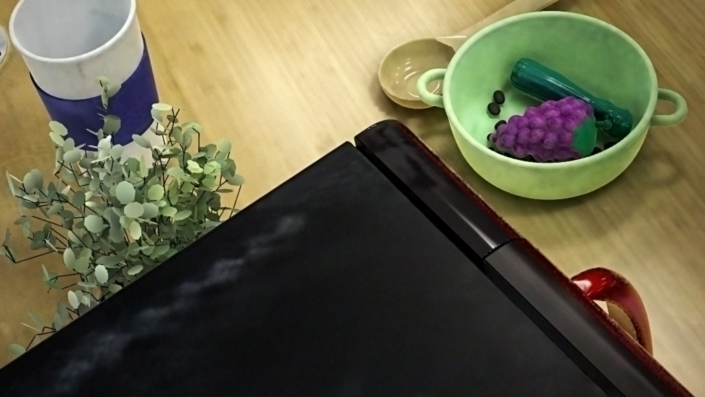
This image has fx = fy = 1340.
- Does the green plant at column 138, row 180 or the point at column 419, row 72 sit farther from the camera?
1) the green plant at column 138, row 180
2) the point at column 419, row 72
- 2
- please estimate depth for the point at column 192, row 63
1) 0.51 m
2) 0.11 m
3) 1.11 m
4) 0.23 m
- 3
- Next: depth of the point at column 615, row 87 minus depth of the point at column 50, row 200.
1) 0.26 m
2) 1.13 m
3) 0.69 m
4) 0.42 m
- 1
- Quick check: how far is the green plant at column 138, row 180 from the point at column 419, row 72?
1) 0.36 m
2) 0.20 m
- 1
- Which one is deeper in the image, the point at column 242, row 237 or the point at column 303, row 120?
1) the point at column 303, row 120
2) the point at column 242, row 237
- 1
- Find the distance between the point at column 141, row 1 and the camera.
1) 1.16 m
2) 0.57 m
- 1
